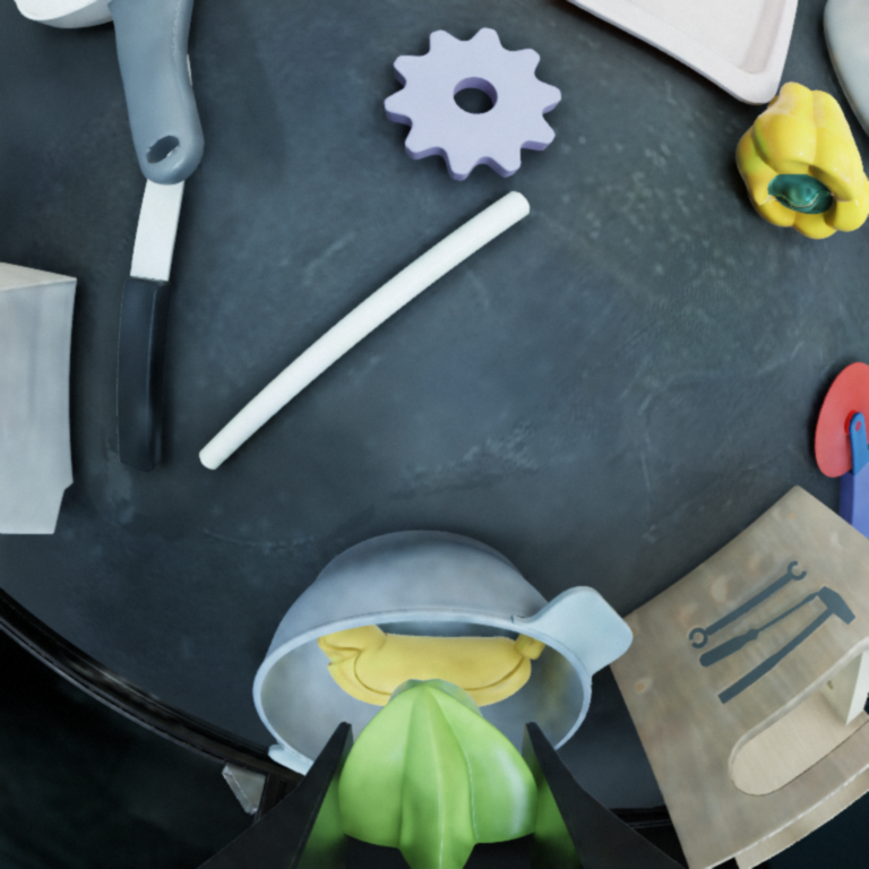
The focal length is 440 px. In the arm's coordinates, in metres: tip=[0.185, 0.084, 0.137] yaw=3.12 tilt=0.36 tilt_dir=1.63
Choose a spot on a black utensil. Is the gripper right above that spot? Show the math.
Black utensil: pixel (136, 304)
Going straight down, the gripper lands at: (434, 573)
Gap right in the picture ≈ -0.100 m
Gap up in the picture ≈ 0.109 m
Picture right, in the arm's axes = (cos(yaw), sin(yaw)) = (cos(3.12), sin(3.12)) = (-1.000, 0.022)
Picture up, in the arm's axes = (-sin(yaw), cos(yaw)) = (-0.022, -1.000)
Move = gap right × picture right + gap up × picture up = -0.100 × (-1.000, 0.022) + 0.109 × (-0.022, -1.000) = (0.098, -0.111) m
New position = tip + move = (0.185, 0.084) + (0.098, -0.111) = (0.283, -0.027) m
Length of the move = √(0.098² + (-0.111)²) = 0.148 m
Lined up (within 0.02 m)? 0.148 ≥ 0.02, so no
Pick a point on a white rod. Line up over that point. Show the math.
White rod: pixel (368, 311)
Going straight down, the gripper lands at: (434, 573)
Gap right in the picture ≈ -0.020 m
Gap up in the picture ≈ 0.100 m
Picture right, in the arm's axes = (cos(yaw), sin(yaw)) = (cos(3.12), sin(3.12)) = (-1.000, 0.022)
Picture up, in the arm's axes = (-sin(yaw), cos(yaw)) = (-0.022, -1.000)
Move = gap right × picture right + gap up × picture up = -0.020 × (-1.000, 0.022) + 0.100 × (-0.022, -1.000) = (0.018, -0.100) m
New position = tip + move = (0.185, 0.084) + (0.018, -0.100) = (0.203, -0.016) m
Length of the move = √(0.018² + (-0.100)²) = 0.102 m
Lined up to begin with (within 0.02 m)? 0.102 ≥ 0.02, so no
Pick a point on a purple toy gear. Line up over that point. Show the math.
Purple toy gear: pixel (516, 92)
Going straight down, the gripper lands at: (434, 573)
Gap right in the picture ≈ 0.023 m
Gap up in the picture ≈ 0.171 m
Picture right, in the arm's axes = (cos(yaw), sin(yaw)) = (cos(3.12), sin(3.12)) = (-1.000, 0.022)
Picture up, in the arm's axes = (-sin(yaw), cos(yaw)) = (-0.022, -1.000)
Move = gap right × picture right + gap up × picture up = 0.023 × (-1.000, 0.022) + 0.171 × (-0.022, -1.000) = (-0.027, -0.170) m
New position = tip + move = (0.185, 0.084) + (-0.027, -0.170) = (0.158, -0.086) m
Length of the move = √((-0.027)² + (-0.170)²) = 0.172 m
Lined up to begin with (within 0.02 m)? 0.172 ≥ 0.02, so no
